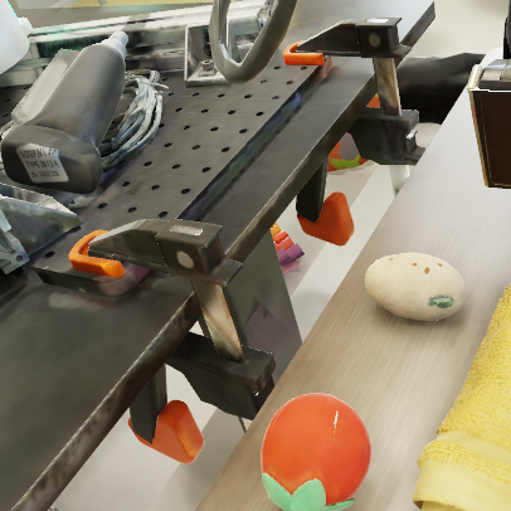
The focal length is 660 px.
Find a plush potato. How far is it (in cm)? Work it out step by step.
Position in the image: (429, 281)
Edge pixels: (365, 280), (465, 291)
Size in the image = sqrt((465 - 365)^2 + (291 - 280)^2) = 101 px
Physical size ≈ 6.0 cm
Depth = focal length * physical size / size in the image = 660 * 6.0 / 101 = 39.2 cm
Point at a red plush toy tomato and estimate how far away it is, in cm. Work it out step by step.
Position in the image: (325, 478)
Edge pixels: (265, 489), (357, 491)
Size in the image = sqrt((357 - 265)^2 + (491 - 489)^2) = 92 px
Physical size ≈ 4.1 cm
Depth = focal length * physical size / size in the image = 660 * 4.1 / 92 = 29.4 cm
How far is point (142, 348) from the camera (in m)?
0.34
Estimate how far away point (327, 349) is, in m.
0.40
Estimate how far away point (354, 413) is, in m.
0.31
